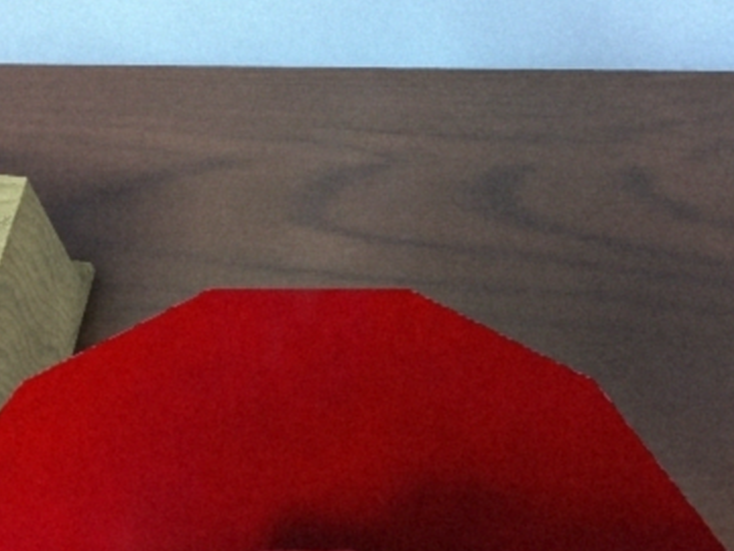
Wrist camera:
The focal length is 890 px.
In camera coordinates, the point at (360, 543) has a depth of 11 cm.
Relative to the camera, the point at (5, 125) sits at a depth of 48 cm.
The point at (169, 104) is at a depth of 49 cm.
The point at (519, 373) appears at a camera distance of 13 cm.
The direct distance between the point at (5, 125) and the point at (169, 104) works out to 9 cm.
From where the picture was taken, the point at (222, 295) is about 13 cm away.
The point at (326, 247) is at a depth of 46 cm.
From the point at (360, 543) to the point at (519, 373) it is 3 cm.
